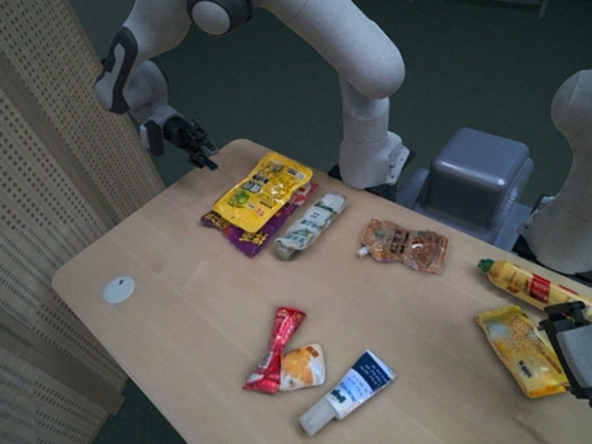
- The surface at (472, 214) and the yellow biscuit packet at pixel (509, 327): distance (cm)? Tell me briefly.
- Roughly 42.6cm.
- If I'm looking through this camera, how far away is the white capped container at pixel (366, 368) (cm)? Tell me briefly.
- About 69.4cm.
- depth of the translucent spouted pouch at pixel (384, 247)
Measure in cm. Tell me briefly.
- Roughly 86.1cm from the viewpoint.
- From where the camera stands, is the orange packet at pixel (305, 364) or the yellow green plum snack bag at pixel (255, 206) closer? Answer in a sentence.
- I'd say the orange packet.
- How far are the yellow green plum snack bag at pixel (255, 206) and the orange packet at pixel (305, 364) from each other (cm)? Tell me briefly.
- approx 40.6cm
